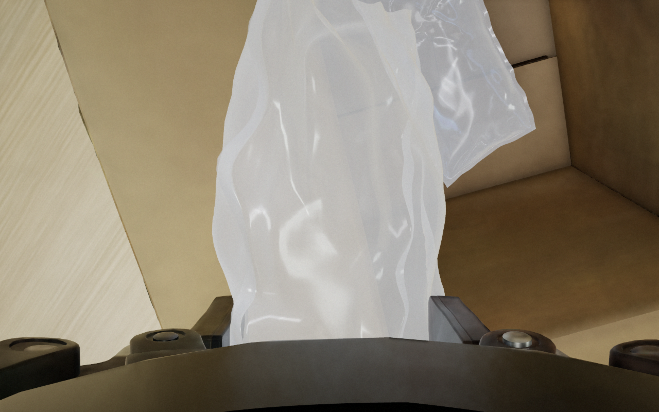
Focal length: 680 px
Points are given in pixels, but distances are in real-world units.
Straight-line distance, point column 136, row 196 to point column 484, row 210: 13.3 inches.
The estimated depth of point column 218, row 3 from the camera is 11.5 inches.
The camera is separated from point column 560, row 15 by 21.6 inches.
The camera's distance to point column 136, row 196 comes out to 11.8 inches.
